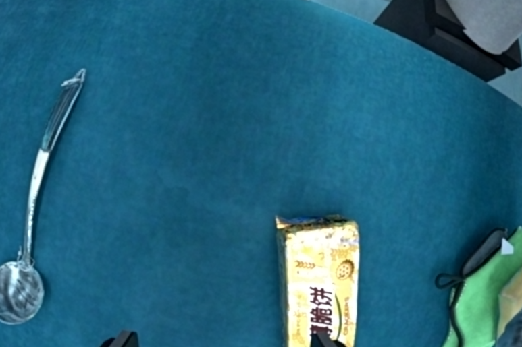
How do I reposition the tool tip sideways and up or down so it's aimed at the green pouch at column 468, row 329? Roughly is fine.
27cm to the right, then 10cm down
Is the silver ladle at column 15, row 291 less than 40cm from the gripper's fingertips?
Yes
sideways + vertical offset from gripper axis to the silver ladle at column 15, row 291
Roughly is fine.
22cm to the left, then 4cm down
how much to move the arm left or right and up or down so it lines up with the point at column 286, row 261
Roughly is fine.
4cm to the right, then 3cm up
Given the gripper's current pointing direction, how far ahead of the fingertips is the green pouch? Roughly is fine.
Roughly 9cm
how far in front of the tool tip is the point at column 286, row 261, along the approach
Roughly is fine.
Roughly 7cm
